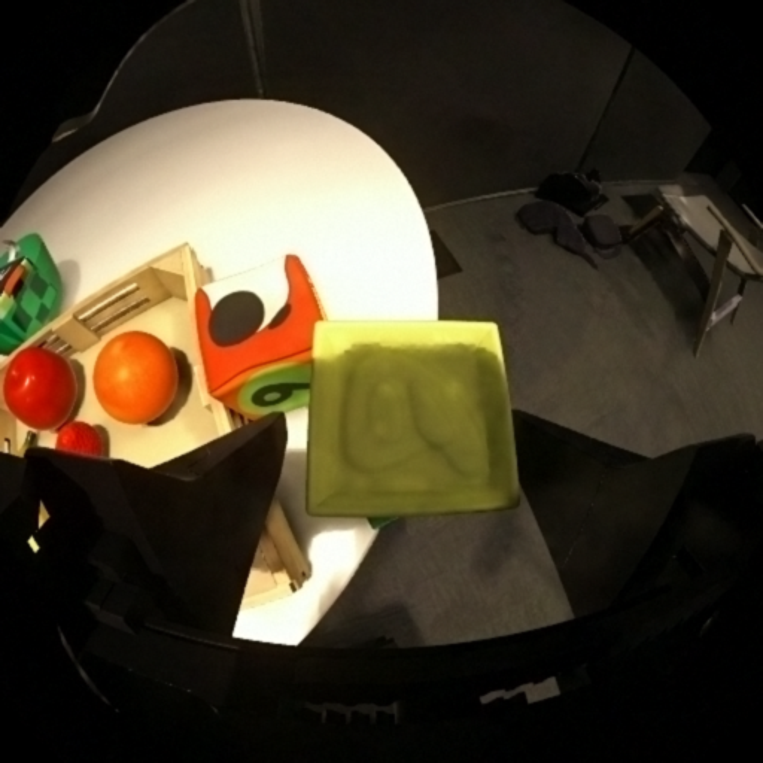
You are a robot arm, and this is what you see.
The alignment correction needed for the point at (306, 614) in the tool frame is 0.057 m to the left and 0.169 m down.
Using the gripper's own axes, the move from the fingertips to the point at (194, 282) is 0.146 m to the left, 0.044 m up and 0.146 m forward.
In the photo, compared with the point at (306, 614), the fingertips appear higher.
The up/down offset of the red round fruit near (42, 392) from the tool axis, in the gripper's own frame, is 0.022 m down.
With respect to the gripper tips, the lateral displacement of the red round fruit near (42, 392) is 0.291 m to the left.
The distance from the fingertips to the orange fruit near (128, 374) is 0.191 m.
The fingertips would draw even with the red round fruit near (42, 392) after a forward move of 0.080 m.
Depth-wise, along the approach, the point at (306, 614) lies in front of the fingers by 0.027 m.
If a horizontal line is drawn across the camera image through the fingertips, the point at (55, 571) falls below it.
